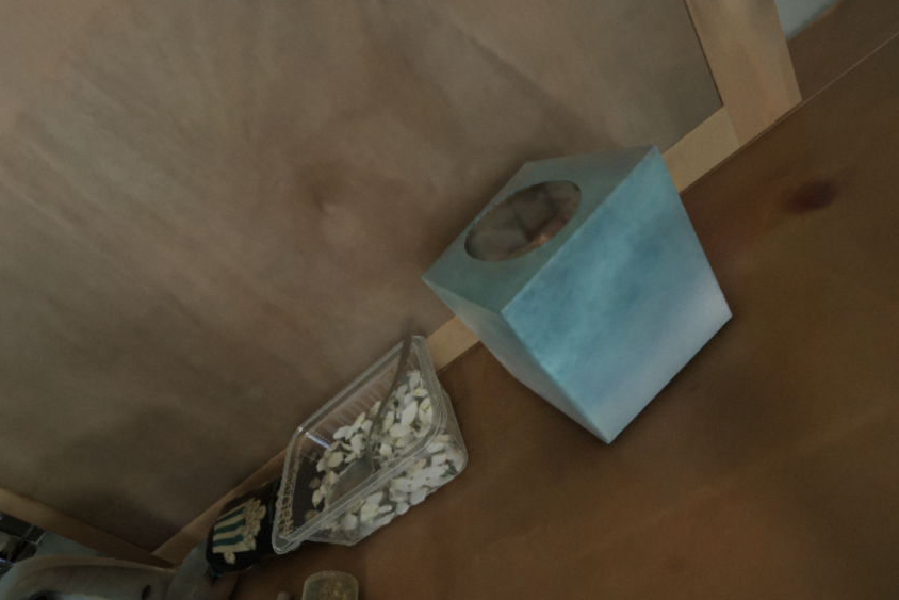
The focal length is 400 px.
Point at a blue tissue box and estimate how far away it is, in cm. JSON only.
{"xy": [527, 275], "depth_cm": 19.8}
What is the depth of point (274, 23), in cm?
27.4
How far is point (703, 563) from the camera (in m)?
0.187
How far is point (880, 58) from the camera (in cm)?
29.3
